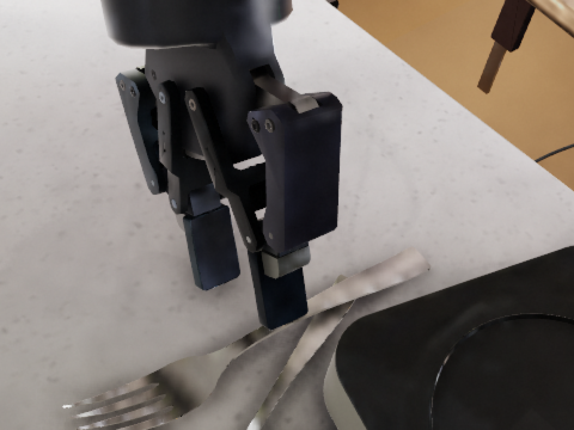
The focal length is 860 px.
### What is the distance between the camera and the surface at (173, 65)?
0.352 m

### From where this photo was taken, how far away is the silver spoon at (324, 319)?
0.418 m

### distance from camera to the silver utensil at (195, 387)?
0.386 m

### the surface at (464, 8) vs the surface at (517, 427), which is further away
The surface at (464, 8)

